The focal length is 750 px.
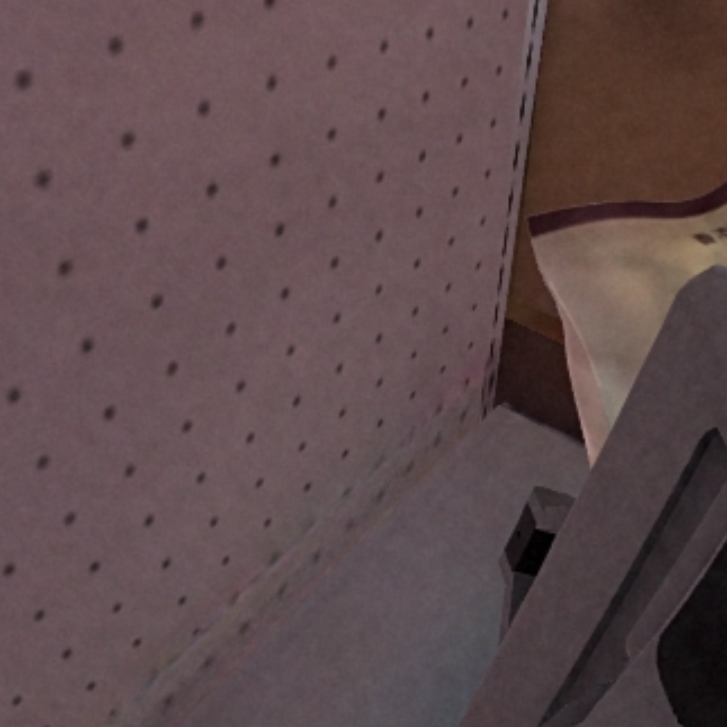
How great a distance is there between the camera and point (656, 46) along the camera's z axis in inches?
11.31

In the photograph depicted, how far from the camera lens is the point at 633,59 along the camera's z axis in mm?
298

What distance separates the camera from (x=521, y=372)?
450 millimetres

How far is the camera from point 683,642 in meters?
0.092

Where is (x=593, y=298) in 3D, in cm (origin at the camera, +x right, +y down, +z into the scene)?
(5.8, -1.7, 18.5)

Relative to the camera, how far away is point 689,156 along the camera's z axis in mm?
302

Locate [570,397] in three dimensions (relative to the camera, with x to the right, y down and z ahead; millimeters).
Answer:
(123, 20, 433)

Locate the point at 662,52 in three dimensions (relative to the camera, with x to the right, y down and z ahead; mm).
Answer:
(123, -138, 287)

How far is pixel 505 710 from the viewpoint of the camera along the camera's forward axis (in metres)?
0.172

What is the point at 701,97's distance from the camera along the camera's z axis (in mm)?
284

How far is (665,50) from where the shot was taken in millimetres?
285

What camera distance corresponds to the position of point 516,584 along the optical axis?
21.6cm
